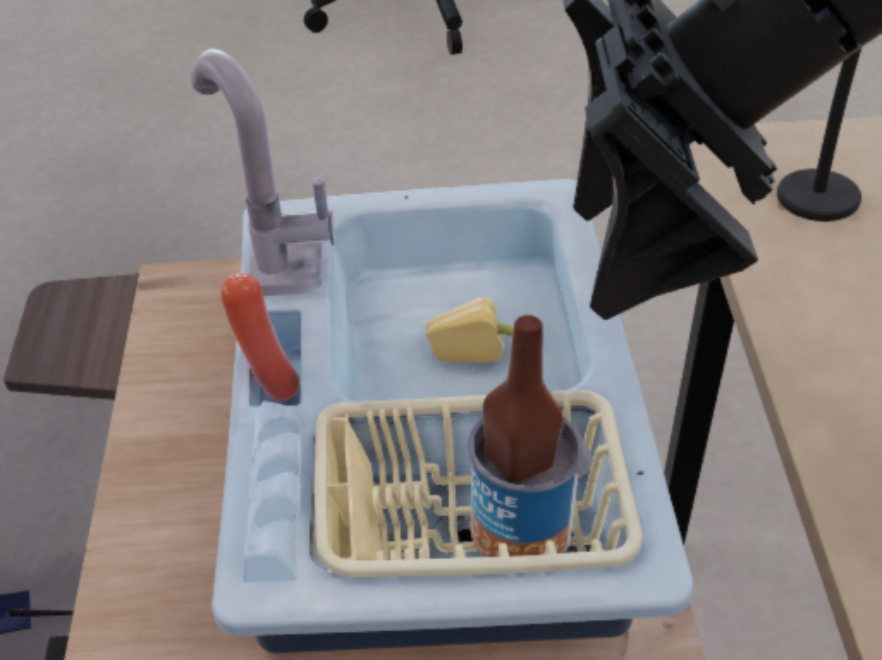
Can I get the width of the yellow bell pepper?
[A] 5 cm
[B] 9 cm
A
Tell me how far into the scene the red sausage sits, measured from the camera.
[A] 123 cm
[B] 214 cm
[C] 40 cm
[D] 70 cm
D
